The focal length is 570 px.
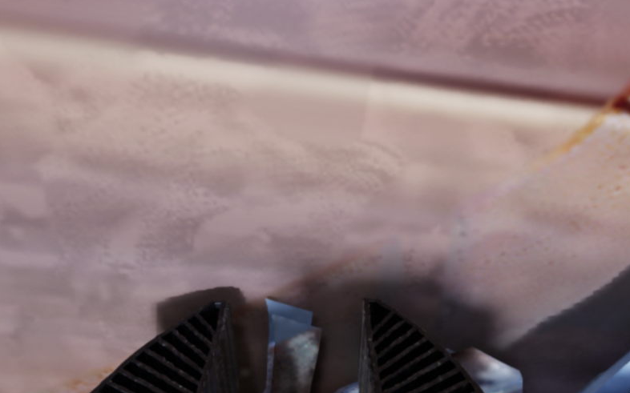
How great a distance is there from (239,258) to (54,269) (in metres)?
0.051

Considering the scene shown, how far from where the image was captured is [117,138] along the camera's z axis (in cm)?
14.1

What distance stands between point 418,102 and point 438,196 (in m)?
0.026

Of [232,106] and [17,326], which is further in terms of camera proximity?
[17,326]

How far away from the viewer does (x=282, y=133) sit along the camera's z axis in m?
0.140

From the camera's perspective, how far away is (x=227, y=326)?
14.5 centimetres

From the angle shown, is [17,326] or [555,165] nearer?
[555,165]

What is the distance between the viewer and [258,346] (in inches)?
6.63

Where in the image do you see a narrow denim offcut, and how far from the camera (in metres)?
(295, 339), 0.161 metres

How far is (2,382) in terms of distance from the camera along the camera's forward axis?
0.580ft

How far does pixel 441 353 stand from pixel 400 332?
0.013m

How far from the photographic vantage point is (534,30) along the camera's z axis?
128 mm

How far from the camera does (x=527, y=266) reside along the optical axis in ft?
0.506

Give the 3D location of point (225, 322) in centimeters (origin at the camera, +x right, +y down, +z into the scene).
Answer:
(-2.3, 3.2, 14.4)

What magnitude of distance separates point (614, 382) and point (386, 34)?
9.9cm

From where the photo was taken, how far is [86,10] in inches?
5.07

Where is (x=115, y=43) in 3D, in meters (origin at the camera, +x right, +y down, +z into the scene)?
(-0.045, -0.035, 0.132)
